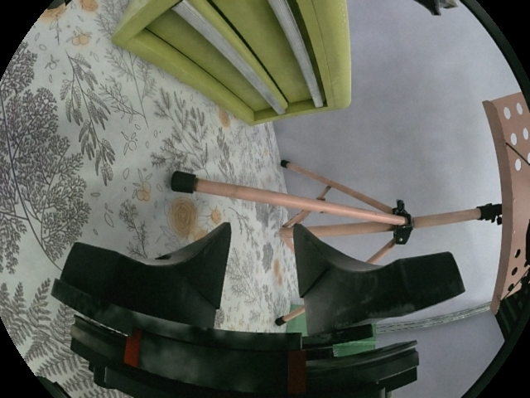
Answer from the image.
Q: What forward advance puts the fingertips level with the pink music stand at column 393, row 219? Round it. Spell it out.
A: five centimetres
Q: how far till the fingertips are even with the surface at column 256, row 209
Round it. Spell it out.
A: thirteen centimetres
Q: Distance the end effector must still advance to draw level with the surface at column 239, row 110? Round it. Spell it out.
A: twenty-one centimetres
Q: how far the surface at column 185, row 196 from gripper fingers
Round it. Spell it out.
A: nine centimetres
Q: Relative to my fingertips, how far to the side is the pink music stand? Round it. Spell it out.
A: right: eighteen centimetres
